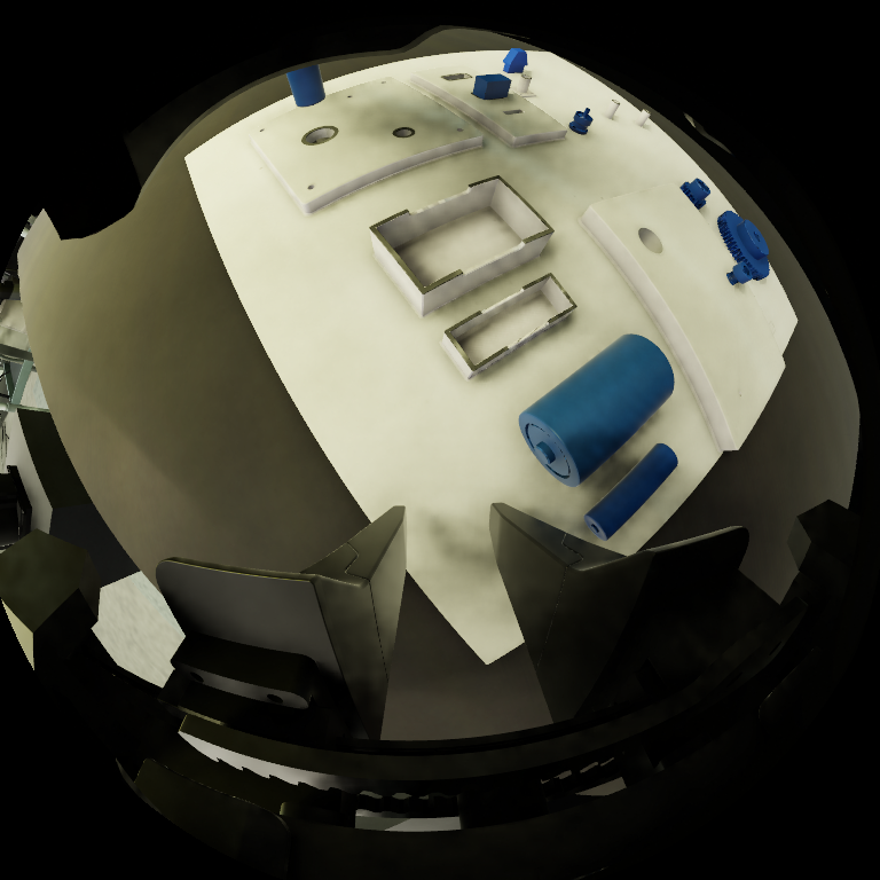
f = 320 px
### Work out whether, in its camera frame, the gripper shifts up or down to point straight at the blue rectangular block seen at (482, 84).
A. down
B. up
B. up

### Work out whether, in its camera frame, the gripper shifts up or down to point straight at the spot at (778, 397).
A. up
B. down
A. up

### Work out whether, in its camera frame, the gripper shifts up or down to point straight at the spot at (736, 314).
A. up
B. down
A. up

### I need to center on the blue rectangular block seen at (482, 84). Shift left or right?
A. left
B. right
B. right

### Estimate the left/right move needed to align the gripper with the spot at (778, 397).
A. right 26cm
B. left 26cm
A. right 26cm

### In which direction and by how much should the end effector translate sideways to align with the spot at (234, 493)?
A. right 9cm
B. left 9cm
B. left 9cm

